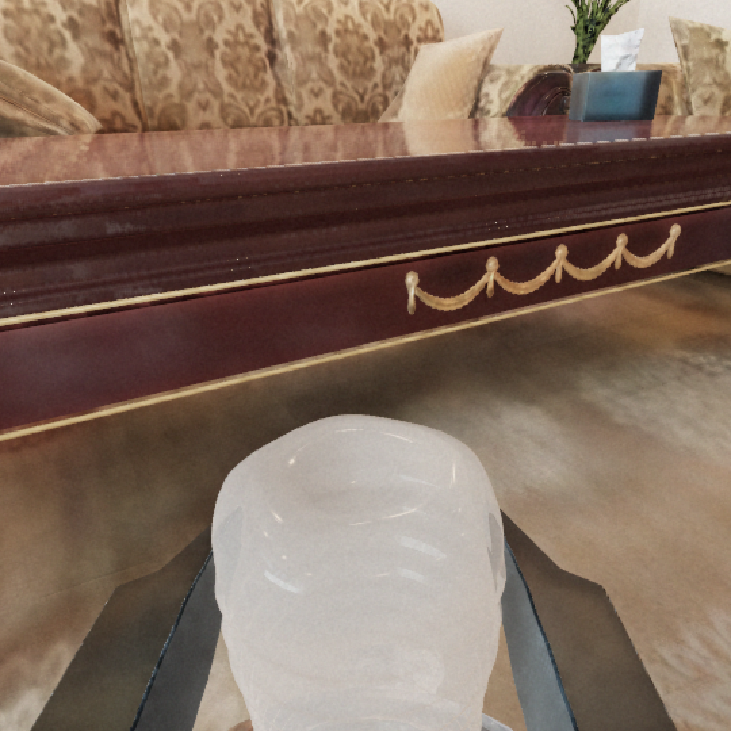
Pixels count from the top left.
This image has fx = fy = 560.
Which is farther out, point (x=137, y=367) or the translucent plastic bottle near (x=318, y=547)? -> point (x=137, y=367)
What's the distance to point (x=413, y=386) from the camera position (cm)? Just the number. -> 122.4
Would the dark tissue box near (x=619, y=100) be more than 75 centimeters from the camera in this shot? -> yep
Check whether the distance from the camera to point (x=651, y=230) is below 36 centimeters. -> nope
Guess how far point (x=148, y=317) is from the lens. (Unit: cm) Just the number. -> 49.6
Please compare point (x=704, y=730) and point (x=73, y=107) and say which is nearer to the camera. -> point (x=704, y=730)
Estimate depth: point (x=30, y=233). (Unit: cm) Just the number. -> 41.6
